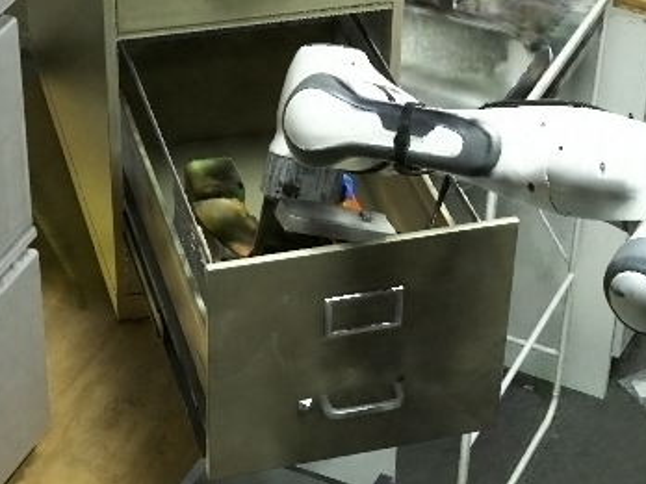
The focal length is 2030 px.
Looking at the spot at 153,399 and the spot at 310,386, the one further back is the spot at 153,399.
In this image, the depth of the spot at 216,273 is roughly 2.13 m.
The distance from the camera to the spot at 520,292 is 3.94 m.
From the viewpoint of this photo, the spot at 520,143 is 2.02 m away.
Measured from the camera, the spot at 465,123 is 2.03 m away.
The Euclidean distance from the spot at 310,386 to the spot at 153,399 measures 0.40 m.
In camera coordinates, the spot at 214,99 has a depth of 2.79 m.
